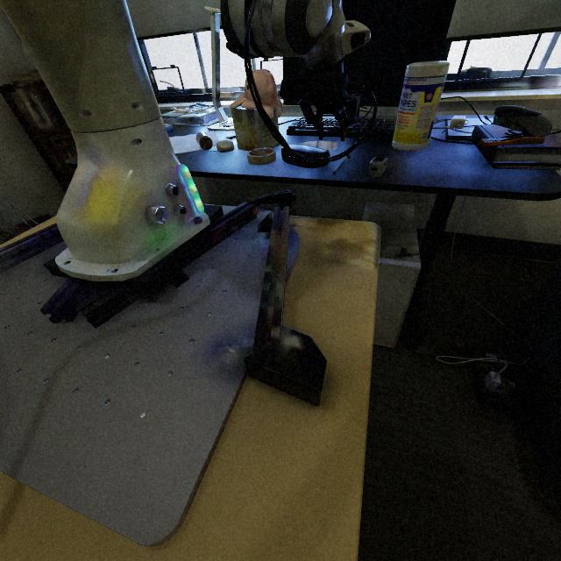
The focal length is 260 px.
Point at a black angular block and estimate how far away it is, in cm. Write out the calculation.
Pixel: (307, 371)
Edges: (278, 390), (303, 334)
Span in pixels = √((303 − 278)² + (390 − 334)²) = 61 px
Physical span ≈ 5.6 cm
Depth = focal length × physical span / span in pixels = 260 × 5.6 / 61 = 23.9 cm
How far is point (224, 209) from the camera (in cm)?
52.7
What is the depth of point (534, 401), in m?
0.930
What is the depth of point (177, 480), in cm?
19.5
